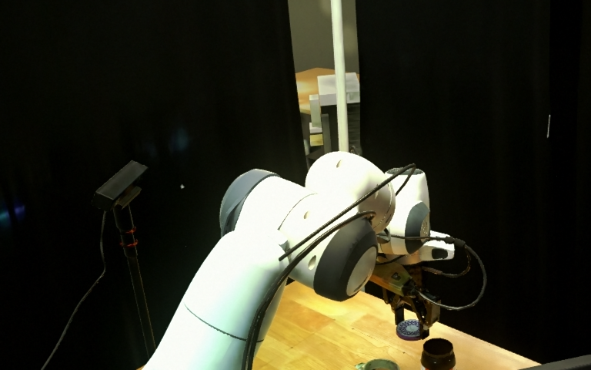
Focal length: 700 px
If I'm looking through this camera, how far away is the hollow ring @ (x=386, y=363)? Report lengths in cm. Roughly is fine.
157 centimetres
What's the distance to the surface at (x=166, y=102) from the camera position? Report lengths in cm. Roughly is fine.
164 centimetres
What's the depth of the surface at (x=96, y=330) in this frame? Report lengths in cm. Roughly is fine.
163 centimetres
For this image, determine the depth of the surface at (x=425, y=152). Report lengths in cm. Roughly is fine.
189 centimetres
